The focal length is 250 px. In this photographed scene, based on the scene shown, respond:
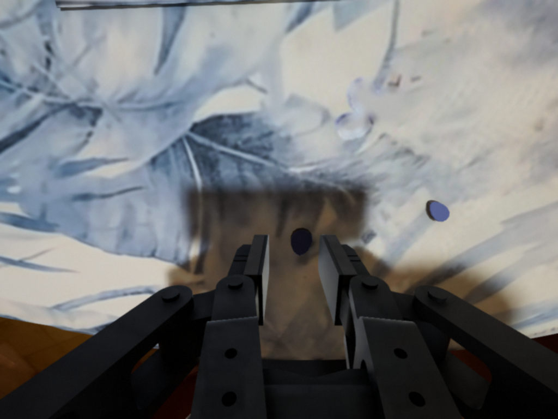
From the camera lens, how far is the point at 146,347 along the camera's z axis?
62 mm

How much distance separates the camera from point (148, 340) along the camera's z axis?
2.44 inches

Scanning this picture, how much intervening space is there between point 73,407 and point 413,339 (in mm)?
69

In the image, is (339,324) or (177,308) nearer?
(177,308)

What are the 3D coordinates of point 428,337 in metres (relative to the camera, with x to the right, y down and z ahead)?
(0.043, 0.037, 0.074)

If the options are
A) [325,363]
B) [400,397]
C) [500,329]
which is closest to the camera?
[400,397]

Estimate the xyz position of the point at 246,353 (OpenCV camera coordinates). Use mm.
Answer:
(-7, 29, 51)

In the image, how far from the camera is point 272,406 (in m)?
0.047

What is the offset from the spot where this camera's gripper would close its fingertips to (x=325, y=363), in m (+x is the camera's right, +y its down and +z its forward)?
(0.053, 0.175, 0.206)

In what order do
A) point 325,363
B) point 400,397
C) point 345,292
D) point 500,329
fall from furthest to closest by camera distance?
point 325,363 > point 345,292 > point 500,329 > point 400,397

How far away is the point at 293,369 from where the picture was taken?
343 mm

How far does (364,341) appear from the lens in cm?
5.7

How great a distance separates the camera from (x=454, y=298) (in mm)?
75

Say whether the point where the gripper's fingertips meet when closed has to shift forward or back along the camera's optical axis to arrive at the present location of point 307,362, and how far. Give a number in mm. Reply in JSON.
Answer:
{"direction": "forward", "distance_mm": 222}

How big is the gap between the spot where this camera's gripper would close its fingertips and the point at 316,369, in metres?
0.278

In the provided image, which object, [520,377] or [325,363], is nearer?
[520,377]

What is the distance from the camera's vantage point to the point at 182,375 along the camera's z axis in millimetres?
75

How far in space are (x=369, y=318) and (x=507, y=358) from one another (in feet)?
0.097

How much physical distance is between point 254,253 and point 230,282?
24 mm

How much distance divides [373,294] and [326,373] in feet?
0.980

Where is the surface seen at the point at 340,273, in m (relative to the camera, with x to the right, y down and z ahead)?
(0.022, 0.022, 0.089)

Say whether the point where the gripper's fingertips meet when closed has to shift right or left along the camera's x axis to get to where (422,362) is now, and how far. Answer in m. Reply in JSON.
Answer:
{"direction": "right", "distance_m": 0.020}

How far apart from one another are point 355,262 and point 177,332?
69 mm

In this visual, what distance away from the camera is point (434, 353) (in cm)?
7.5

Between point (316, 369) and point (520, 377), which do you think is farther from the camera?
point (316, 369)

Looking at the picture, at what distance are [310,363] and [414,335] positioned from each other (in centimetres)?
33.5

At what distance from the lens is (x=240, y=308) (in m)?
0.071
